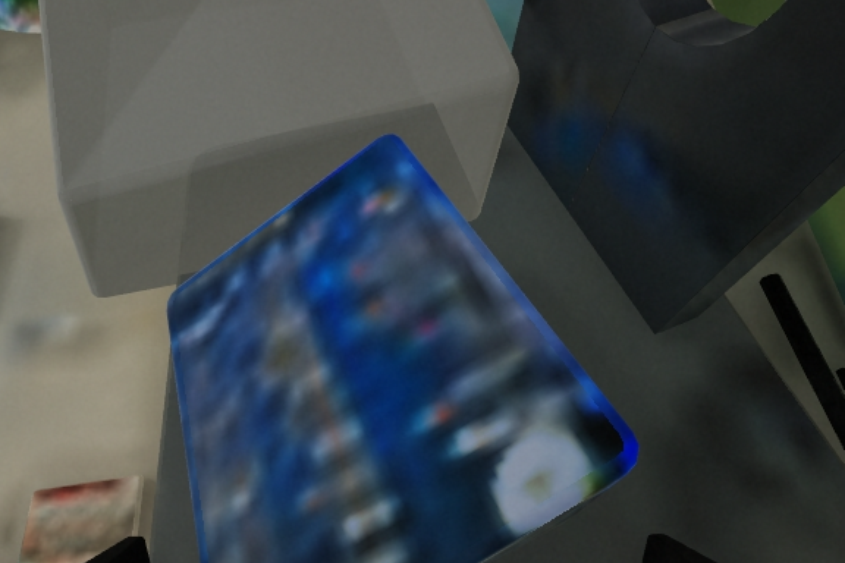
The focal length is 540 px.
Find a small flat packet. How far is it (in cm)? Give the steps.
Location: (79, 516)
Edges: (23, 535), (139, 518)
Apparent size = √((139 − 23)² + (535 − 518)²) = 117 px
True size ≈ 3.1 cm
Distance = focal length × true size ÷ apparent size = 540 × 3.1 ÷ 117 = 14.3 cm
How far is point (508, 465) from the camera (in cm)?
9.3
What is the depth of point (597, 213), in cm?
16.4
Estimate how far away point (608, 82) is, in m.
0.140
